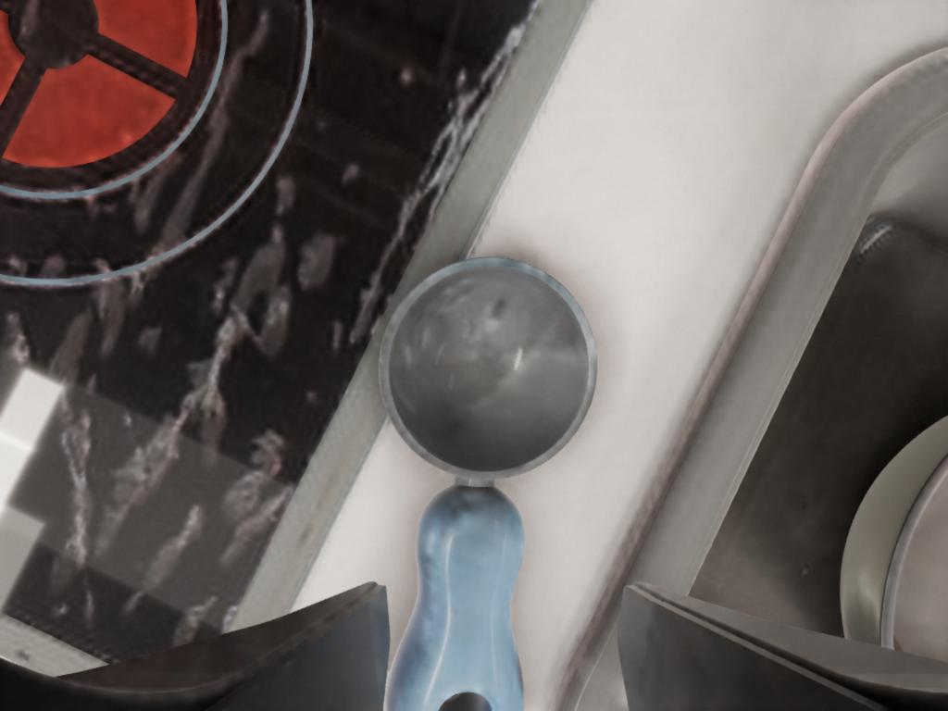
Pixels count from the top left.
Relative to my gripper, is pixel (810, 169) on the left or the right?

right

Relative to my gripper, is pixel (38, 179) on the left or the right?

left

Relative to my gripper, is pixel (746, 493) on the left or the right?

right

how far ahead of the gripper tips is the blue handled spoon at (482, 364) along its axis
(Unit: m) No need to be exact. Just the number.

0.05

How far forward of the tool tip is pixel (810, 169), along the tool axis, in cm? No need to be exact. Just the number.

7

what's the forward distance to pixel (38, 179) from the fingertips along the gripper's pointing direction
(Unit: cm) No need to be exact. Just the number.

6

